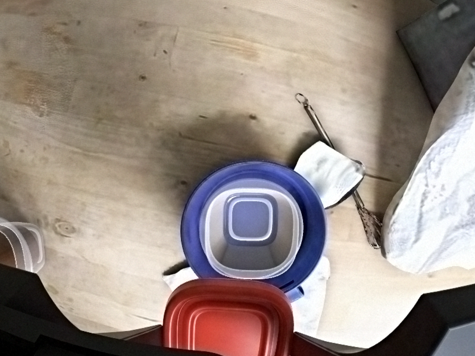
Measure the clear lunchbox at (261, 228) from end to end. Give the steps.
Physical span: about 7.3 cm
Edges: (199, 228), (302, 228)
Apparent span = 302 - 199 = 103 px
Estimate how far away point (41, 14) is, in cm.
25.4
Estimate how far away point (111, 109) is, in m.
0.258
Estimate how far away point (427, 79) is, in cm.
27.0
